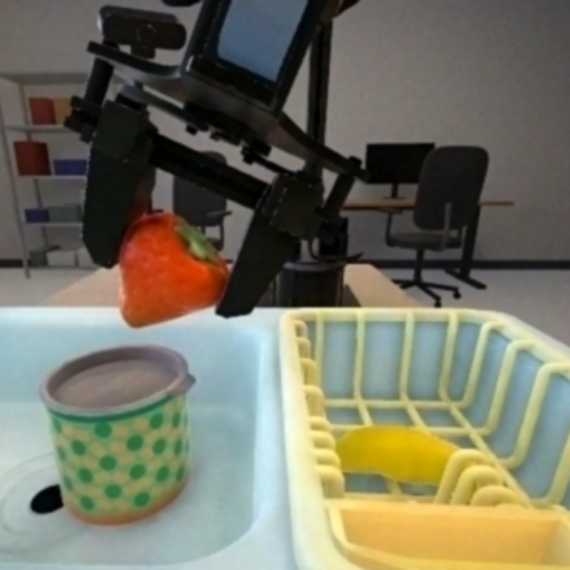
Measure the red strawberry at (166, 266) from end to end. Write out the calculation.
True size ≈ 3.7 cm
Edge pixels: (152, 214), (181, 316)
Size in the image = √((181 − 152)² + (316 − 214)²) = 106 px
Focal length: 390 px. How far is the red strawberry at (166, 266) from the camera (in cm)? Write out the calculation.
Distance from the camera = focal length × true size / size in the image = 390 × 3.7 / 106 = 13.6 cm
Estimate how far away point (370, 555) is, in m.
0.085
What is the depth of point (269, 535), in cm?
9.7
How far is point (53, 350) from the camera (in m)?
0.251
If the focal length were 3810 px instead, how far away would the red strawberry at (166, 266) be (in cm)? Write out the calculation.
Distance from the camera = focal length × true size / size in the image = 3810 × 3.7 / 106 = 133.0 cm
